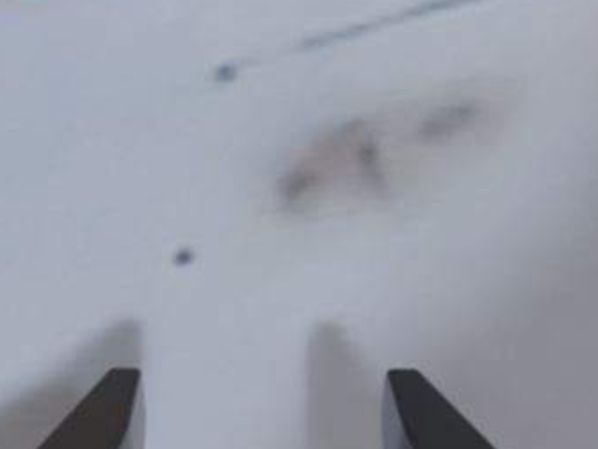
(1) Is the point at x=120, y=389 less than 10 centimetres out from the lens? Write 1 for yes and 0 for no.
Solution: 0
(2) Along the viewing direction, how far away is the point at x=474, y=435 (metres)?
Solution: 0.120 metres
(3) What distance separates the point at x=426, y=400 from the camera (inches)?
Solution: 5.0 inches
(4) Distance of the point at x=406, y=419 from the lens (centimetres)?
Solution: 12.4 centimetres
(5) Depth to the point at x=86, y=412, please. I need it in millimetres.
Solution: 123 millimetres
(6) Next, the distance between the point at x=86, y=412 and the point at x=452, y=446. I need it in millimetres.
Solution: 41 millimetres
